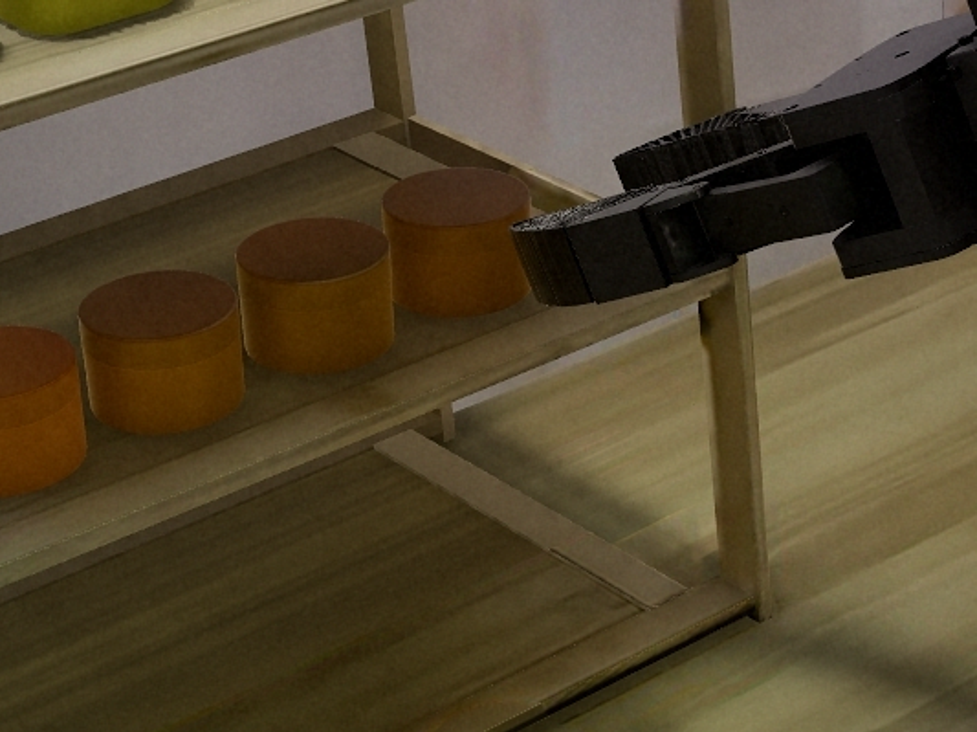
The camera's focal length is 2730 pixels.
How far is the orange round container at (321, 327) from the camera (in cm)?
91.6
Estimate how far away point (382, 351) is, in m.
0.919
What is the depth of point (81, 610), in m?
1.039
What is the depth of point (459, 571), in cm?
104.4
